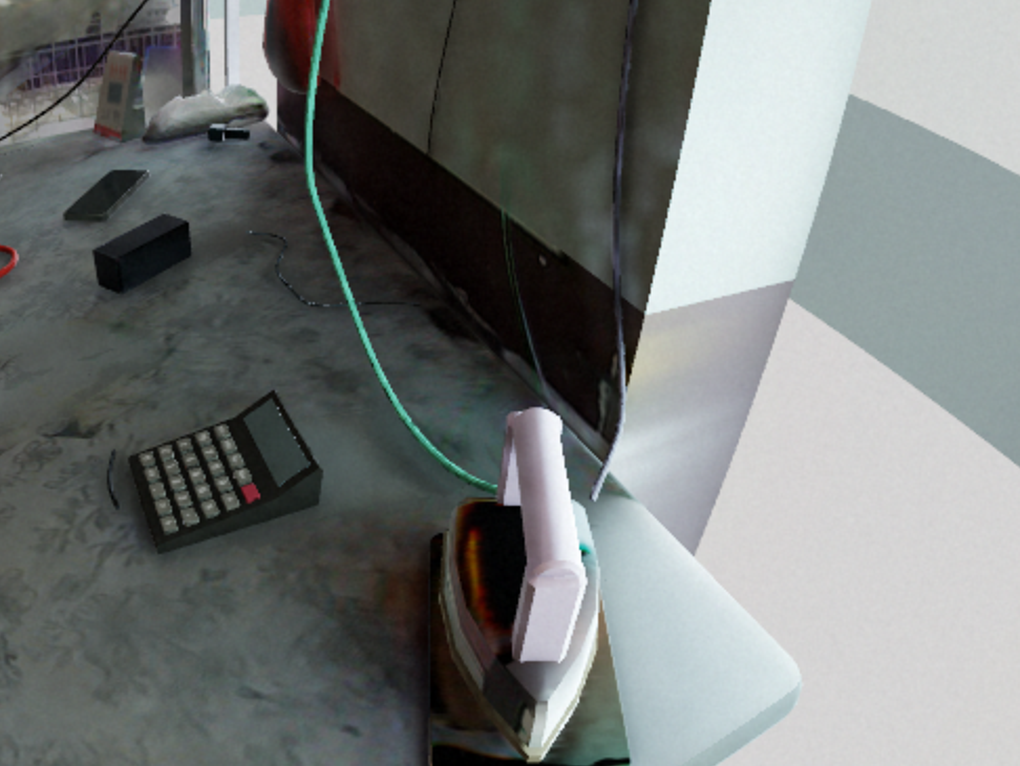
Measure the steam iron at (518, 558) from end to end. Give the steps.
Real span ≈ 21.7 cm
Edge pixels: (518, 411), (518, 750)
Span in pixels = 750 − 411 = 339 px
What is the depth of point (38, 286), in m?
0.838
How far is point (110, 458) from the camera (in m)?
0.623
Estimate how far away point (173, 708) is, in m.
0.445
